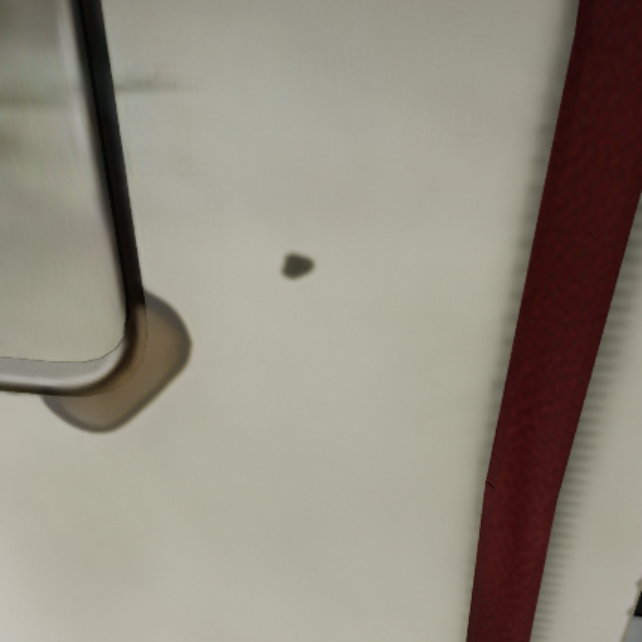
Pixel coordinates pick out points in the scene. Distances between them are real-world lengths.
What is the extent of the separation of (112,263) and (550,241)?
0.277ft

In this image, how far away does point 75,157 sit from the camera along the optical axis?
5.59 inches

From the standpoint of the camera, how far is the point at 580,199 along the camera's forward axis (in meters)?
0.124

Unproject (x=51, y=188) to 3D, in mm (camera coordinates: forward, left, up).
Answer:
(146, 52, 25)

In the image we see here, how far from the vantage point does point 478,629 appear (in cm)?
17.6

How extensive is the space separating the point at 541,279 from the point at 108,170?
3.24 inches

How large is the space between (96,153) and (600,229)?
0.299 ft

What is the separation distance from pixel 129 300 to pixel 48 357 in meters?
0.026

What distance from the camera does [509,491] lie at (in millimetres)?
154

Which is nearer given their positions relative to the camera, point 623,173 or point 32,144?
point 623,173

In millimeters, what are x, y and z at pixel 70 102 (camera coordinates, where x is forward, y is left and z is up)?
(137, 45, 39)

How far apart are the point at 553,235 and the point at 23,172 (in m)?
0.099

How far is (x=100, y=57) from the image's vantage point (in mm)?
133

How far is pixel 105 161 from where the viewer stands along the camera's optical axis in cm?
14.1

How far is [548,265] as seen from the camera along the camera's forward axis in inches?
5.13

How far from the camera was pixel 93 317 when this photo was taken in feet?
0.517

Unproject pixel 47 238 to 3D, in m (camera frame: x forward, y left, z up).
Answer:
(0.151, 0.055, 0.016)

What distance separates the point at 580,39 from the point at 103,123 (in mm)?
82

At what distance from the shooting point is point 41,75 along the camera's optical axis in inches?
5.36
